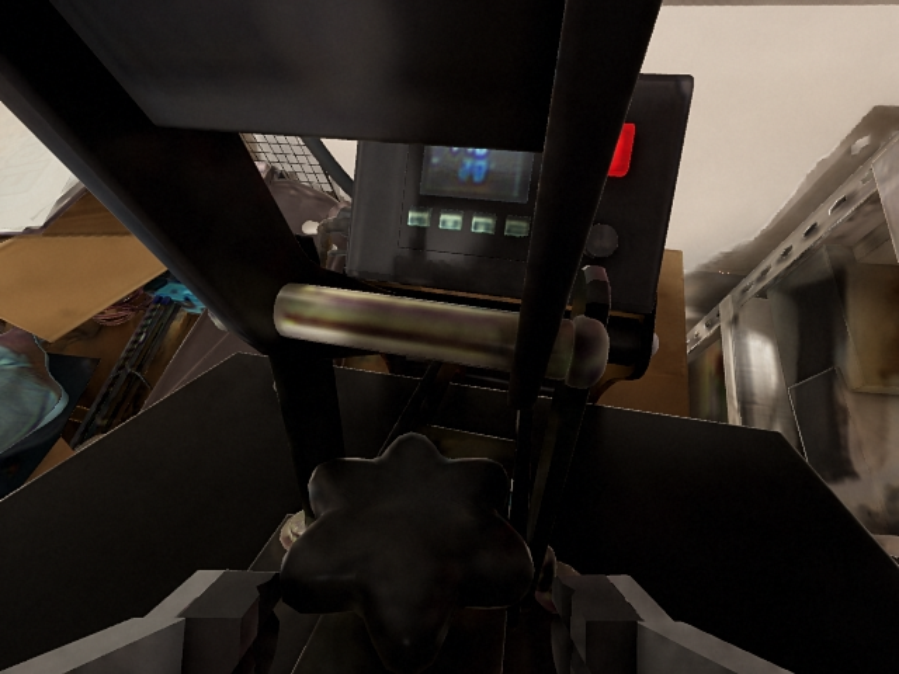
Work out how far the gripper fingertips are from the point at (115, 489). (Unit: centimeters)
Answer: ~18.2 centimeters
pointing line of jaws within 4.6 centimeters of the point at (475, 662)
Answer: yes
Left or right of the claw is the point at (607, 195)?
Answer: right
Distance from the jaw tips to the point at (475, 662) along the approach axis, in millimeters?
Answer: ~17 millimeters
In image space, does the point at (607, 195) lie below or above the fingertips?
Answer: above
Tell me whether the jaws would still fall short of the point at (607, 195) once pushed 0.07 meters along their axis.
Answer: yes
